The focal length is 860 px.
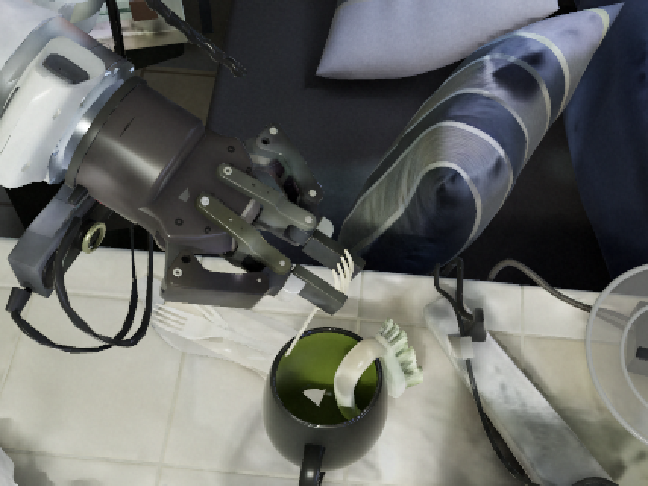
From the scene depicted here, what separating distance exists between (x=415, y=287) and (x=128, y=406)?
283 mm

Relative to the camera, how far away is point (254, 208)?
52.3 cm

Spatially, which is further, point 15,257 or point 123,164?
point 15,257

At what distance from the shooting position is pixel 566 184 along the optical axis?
153.3cm

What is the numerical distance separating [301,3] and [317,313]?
109.4 centimetres

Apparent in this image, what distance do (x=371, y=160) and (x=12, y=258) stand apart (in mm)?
1063

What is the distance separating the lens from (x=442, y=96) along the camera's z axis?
1192 mm

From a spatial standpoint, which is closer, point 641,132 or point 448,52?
point 641,132

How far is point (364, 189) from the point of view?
1.288m

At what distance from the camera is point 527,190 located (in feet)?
4.996

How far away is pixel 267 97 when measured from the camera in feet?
5.298

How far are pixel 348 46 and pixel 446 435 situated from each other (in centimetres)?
98.3

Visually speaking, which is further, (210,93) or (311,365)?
(210,93)

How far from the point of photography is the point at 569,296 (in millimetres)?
815

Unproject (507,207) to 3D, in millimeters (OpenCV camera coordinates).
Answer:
(321, -62, 1503)

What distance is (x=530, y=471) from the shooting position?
2.343 feet

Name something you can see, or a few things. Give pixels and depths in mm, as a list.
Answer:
- plastic fork (351, 265): 523 mm
- striped pillow (483, 148): 1061 mm
- scrub brush (395, 348): 678 mm

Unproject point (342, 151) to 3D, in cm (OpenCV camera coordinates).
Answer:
(3.3, -16.6, 155.5)
